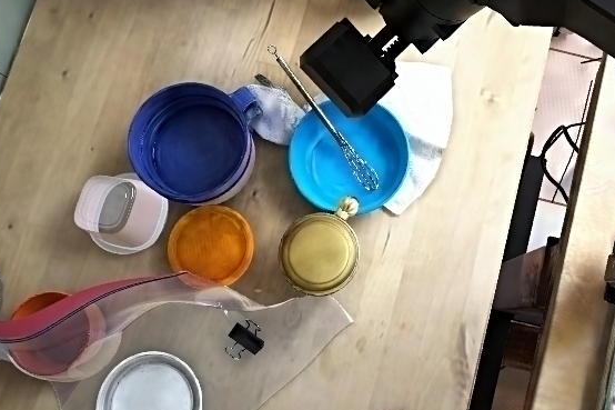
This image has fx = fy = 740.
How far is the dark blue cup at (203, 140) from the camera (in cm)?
67.9
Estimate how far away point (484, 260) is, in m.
0.729
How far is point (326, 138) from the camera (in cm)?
74.2
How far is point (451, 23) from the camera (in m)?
0.495
